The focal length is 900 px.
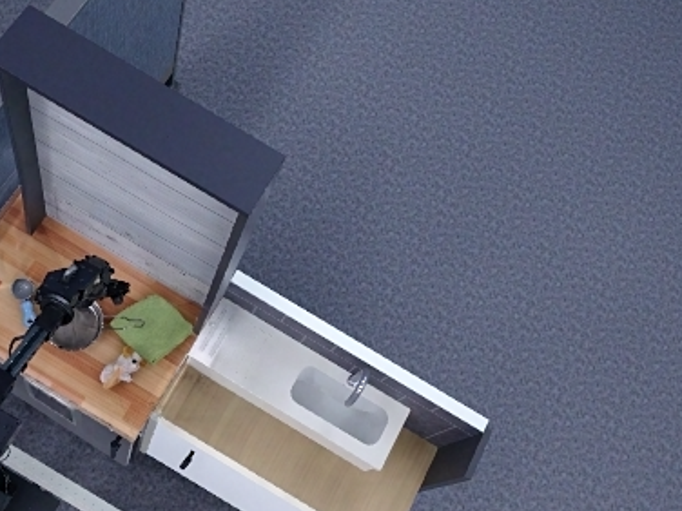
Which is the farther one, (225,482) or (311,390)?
(225,482)

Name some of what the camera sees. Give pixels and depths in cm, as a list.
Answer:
- green cloth [164, 337]: 148.6 cm
- white cupboard [251, 490]: 167.2 cm

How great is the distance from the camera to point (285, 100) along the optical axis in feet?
7.806

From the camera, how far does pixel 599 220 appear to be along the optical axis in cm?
249.3

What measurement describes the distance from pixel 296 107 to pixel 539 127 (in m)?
0.689

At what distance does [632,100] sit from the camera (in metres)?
2.651

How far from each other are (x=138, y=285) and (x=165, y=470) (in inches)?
25.79

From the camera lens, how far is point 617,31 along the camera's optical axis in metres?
2.722

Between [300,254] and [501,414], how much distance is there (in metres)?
0.625

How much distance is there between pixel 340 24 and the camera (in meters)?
2.498

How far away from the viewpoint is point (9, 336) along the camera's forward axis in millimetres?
1435

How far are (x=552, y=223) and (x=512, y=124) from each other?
0.990 feet

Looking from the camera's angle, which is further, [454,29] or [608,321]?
[454,29]

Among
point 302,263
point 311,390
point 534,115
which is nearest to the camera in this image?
point 311,390

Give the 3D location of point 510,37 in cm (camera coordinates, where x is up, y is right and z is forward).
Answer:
(63.1, 48.8, 262.2)

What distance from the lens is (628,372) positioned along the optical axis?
7.762ft

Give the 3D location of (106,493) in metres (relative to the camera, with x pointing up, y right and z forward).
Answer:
(-0.520, -0.513, 1.961)

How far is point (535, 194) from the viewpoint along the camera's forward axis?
2.471 meters
